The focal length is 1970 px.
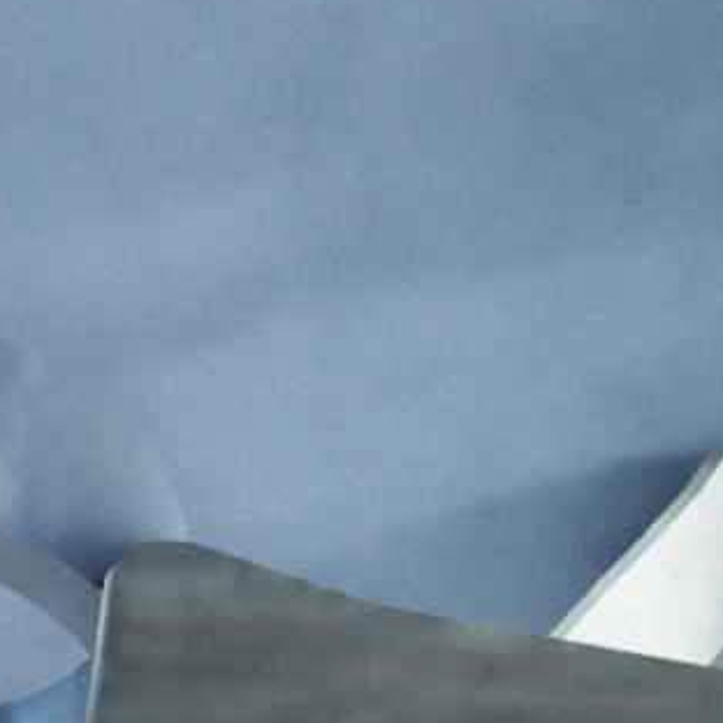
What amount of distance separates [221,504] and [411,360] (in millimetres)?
14

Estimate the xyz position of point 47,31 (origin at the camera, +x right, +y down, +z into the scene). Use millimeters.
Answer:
(-15, -16, 95)

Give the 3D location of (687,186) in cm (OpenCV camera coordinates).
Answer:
(1.6, -0.9, 10.1)

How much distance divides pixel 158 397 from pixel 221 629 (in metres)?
0.069

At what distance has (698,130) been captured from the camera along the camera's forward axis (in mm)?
99

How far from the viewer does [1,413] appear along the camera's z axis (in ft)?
0.239

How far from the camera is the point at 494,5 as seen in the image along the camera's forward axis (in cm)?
9.5

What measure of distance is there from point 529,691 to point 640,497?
8.3 centimetres

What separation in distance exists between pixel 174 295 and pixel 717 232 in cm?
2.8

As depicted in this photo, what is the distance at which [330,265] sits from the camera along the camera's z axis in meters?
0.102

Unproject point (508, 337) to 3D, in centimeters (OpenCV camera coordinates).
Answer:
(0.8, -0.1, 10.5)

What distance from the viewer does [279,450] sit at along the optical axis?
109 millimetres

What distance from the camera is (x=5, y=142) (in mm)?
98

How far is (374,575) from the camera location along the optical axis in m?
0.114

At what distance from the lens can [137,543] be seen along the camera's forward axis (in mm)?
74

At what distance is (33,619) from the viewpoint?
0.377 feet
